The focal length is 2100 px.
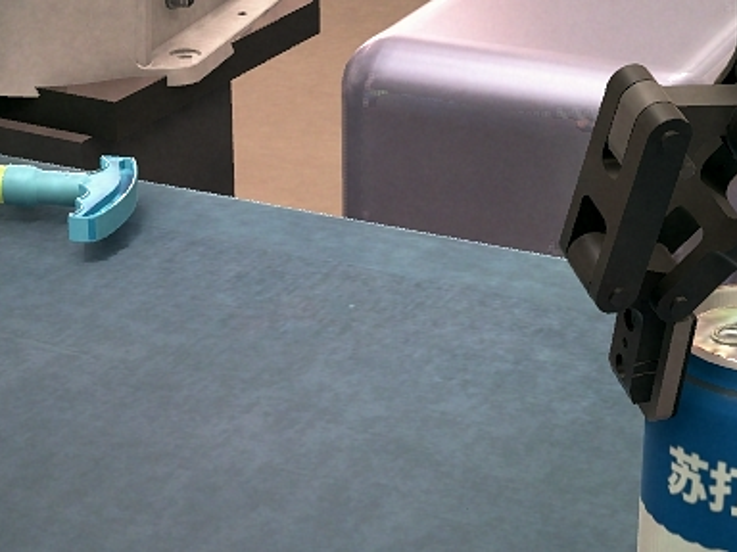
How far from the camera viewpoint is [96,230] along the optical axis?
896 millimetres

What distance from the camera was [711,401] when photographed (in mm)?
561

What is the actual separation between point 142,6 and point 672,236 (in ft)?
1.831

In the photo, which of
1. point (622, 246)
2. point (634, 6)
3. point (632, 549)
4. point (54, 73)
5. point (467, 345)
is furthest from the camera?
point (634, 6)

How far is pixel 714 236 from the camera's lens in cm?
53.1

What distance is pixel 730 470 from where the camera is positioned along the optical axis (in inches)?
22.22

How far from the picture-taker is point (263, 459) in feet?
2.427

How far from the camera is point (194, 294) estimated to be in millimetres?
868

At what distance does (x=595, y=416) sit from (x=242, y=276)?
0.186m

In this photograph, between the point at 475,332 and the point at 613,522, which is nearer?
the point at 613,522

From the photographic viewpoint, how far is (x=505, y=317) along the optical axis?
847 millimetres

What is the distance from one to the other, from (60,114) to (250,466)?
0.368 meters

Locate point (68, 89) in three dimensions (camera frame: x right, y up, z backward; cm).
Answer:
(-15.0, 9.4, -105.1)

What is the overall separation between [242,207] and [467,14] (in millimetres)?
231

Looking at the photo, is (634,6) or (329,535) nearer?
(329,535)

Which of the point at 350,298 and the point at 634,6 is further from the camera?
the point at 634,6

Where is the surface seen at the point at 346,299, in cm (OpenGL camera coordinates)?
(-0.9, -1.0, -86.2)

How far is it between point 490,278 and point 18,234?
0.212m

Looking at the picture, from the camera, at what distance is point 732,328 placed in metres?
0.582

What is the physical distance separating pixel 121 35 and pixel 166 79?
3.2 centimetres

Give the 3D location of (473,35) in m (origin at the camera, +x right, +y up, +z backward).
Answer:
(0.054, 0.125, -1.092)

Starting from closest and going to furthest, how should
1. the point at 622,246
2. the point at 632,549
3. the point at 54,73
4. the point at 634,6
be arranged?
the point at 622,246, the point at 632,549, the point at 54,73, the point at 634,6

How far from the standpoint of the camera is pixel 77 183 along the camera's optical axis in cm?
93.0
